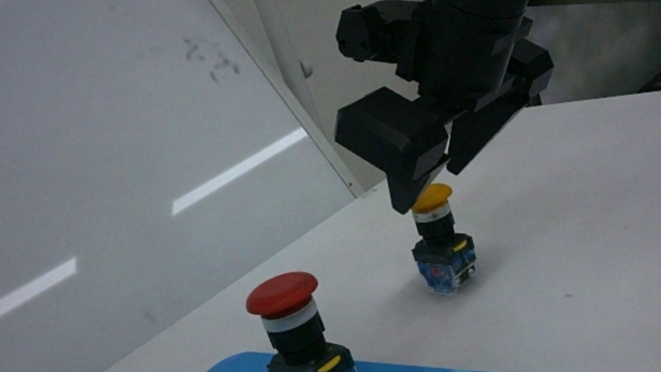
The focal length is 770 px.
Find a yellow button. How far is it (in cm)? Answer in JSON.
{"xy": [450, 267], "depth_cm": 57.8}
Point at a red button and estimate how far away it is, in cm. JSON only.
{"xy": [297, 323], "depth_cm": 39.0}
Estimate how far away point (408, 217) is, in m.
0.78
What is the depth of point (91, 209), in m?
0.71
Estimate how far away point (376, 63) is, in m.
1.52
